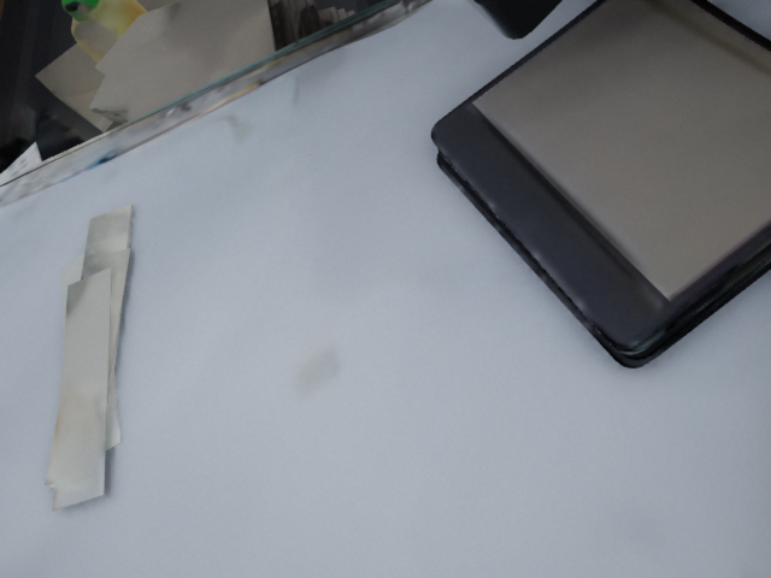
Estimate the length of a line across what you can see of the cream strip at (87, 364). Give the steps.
Physical size ≈ 17.0 cm
Endpoints: (78, 503), (94, 274)
Apparent size = √((94 - 78)² + (503 - 274)²) = 230 px
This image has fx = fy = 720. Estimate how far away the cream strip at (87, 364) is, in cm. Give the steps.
Depth = focal length · physical size / apparent size = 720 · 17.0 / 230 = 53.2 cm
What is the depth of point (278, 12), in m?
0.661
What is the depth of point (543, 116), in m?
0.408
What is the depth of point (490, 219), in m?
0.421
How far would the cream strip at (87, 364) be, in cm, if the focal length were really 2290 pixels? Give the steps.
Depth = focal length · physical size / apparent size = 2290 · 17.0 / 230 = 169.3 cm
